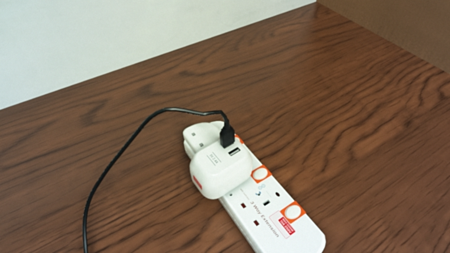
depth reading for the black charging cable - 27.3 cm
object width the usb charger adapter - 6.7 cm
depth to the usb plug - 29.2 cm
